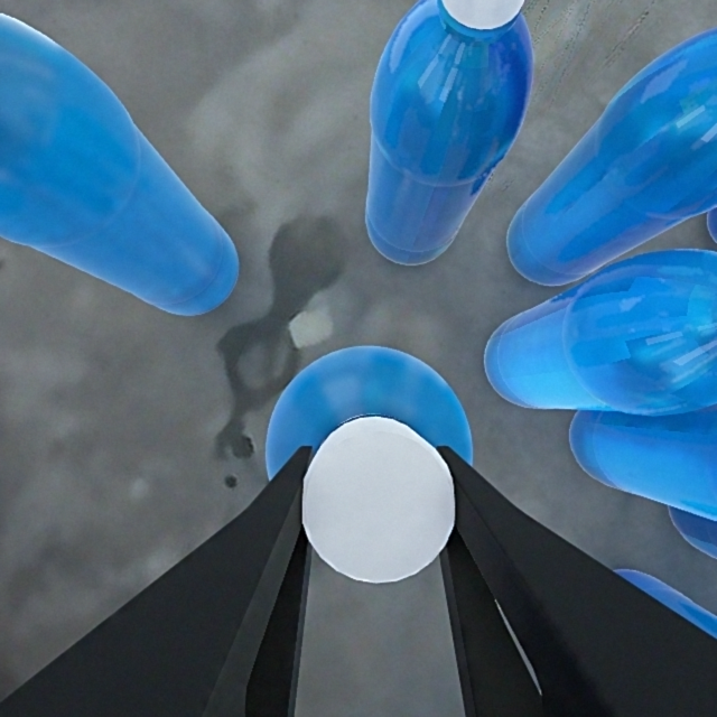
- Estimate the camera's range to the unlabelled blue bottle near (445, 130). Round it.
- 0.20 m
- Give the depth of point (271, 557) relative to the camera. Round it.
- 0.06 m
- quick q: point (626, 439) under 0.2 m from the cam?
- No
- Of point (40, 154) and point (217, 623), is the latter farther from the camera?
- No
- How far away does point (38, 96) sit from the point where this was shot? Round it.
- 0.15 m
